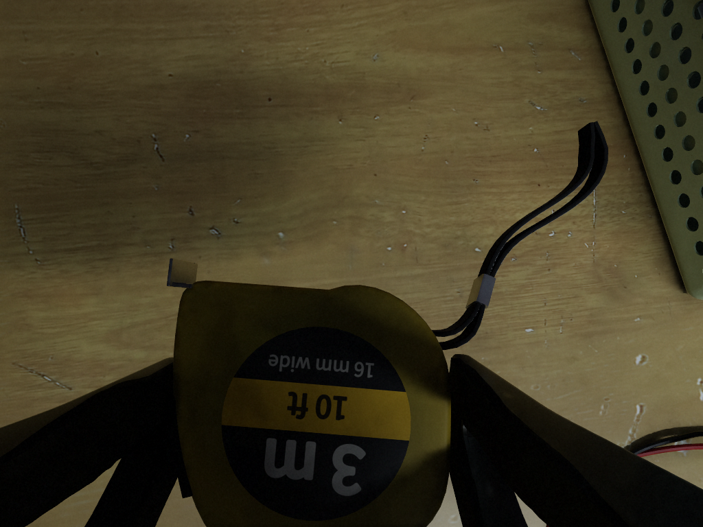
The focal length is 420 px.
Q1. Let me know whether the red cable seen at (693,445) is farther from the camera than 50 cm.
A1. no

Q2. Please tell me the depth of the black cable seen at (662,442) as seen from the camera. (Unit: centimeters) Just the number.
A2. 24.1

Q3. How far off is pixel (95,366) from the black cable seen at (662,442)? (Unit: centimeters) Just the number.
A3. 31.7

